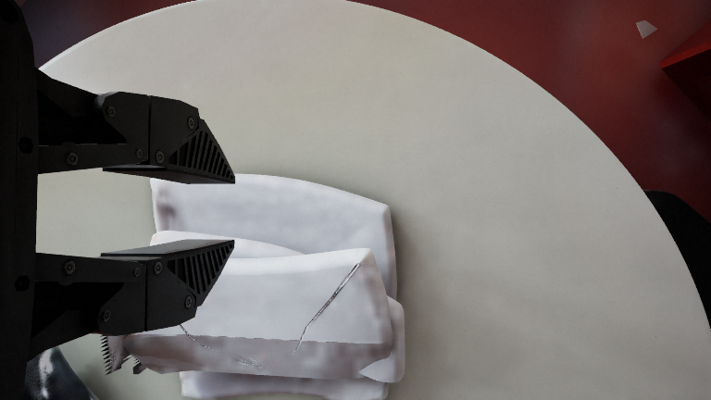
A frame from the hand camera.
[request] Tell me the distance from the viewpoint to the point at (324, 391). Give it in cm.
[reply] 32.0
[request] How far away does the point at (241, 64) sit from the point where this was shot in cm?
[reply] 32.4
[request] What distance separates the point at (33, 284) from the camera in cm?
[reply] 6.7
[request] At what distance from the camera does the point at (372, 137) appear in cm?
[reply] 31.5
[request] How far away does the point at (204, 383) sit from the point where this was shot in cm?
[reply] 33.5
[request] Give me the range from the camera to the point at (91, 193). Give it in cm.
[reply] 35.0
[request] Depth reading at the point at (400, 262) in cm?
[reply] 32.0
